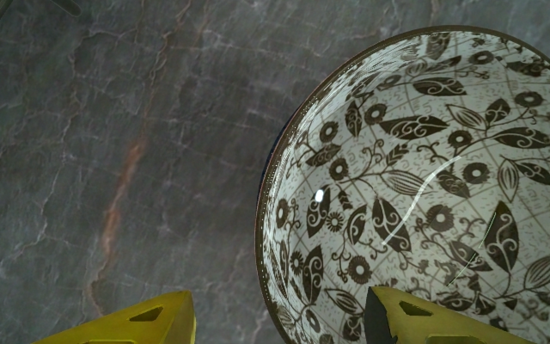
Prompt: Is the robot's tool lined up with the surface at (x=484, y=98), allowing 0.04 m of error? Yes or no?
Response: no

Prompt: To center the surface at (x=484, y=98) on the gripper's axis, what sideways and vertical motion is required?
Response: right 0.073 m, up 0.022 m

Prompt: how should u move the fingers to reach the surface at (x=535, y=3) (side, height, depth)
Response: right 0.119 m, up 0.042 m, forward 0.138 m

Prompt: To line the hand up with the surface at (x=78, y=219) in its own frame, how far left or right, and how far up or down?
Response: left 0.092 m, down 0.042 m

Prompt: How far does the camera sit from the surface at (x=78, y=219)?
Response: about 0.195 m

